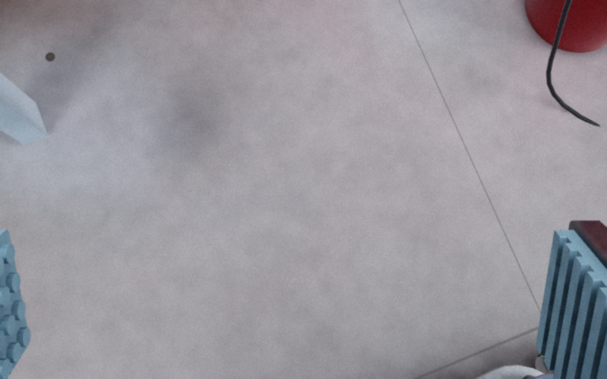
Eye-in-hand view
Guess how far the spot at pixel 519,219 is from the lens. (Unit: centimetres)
~103.1 cm
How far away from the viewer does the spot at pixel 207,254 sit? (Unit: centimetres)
~101.5 cm
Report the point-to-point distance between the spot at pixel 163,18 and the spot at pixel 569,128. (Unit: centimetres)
~67.5 cm
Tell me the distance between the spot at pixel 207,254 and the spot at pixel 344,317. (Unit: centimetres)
~22.8 cm
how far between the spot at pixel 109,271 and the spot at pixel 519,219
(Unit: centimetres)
~63.2 cm
